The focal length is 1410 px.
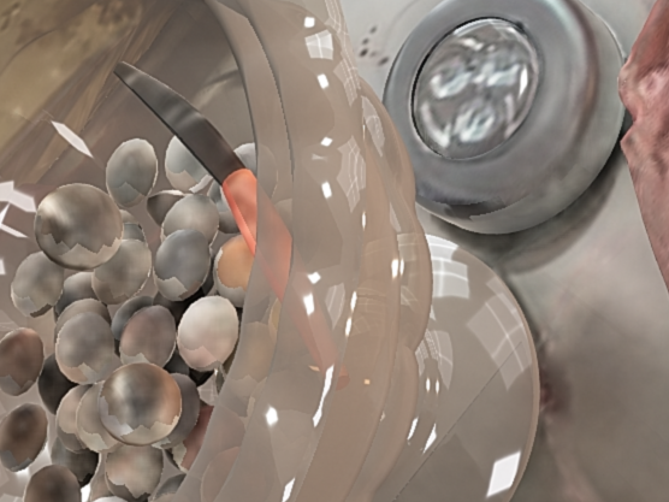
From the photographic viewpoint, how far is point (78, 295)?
1.170ft

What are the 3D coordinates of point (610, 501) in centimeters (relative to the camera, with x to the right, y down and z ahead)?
(6.9, 6.3, 35.3)

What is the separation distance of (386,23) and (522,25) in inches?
2.89

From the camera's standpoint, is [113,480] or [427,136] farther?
[427,136]

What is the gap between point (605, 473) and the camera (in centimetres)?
35.6

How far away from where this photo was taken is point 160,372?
11.54 inches

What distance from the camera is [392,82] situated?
40.6 cm

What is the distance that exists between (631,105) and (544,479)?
11.2 cm

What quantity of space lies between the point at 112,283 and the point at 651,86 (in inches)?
5.17

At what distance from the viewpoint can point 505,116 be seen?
0.376m

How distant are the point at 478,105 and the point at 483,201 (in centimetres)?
2.7

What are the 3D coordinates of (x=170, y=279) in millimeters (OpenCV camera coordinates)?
(-37, 7, 322)

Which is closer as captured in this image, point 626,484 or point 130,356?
point 130,356

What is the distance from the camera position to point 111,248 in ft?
1.041

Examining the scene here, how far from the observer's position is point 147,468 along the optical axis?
32.3 cm

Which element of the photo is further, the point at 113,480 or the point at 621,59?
the point at 621,59

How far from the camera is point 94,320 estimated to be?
0.337m

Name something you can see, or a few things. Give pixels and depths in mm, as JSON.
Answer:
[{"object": "shiny bobble", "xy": [138, 399], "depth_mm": 287}, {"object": "round silver puck light", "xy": [538, 114], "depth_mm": 370}]
